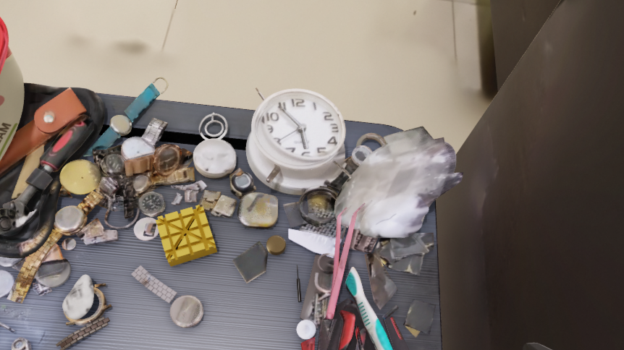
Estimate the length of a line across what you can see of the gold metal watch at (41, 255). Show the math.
True size ≈ 13.1 cm
Opposite edges: (8, 296), (94, 191)
Apparent size = √((94 − 8)² + (296 − 191)²) = 136 px
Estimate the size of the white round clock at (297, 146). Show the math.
True size ≈ 11.9 cm
Opposite edges: (297, 195), (299, 89)
Apparent size = √((299 − 297)² + (195 − 89)²) = 106 px
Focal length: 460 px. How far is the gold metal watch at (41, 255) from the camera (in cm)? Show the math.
Depth = focal length × true size / apparent size = 460 × 13.1 / 136 = 44.3 cm
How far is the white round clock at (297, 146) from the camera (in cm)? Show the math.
Depth = focal length × true size / apparent size = 460 × 11.9 / 106 = 51.6 cm
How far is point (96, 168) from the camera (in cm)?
50.2
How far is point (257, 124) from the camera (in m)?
0.504
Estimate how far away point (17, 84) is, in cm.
50.8
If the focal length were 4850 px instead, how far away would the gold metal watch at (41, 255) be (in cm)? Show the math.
Depth = focal length × true size / apparent size = 4850 × 13.1 / 136 = 467.2 cm
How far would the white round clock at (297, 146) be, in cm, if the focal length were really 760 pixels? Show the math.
Depth = focal length × true size / apparent size = 760 × 11.9 / 106 = 85.3 cm
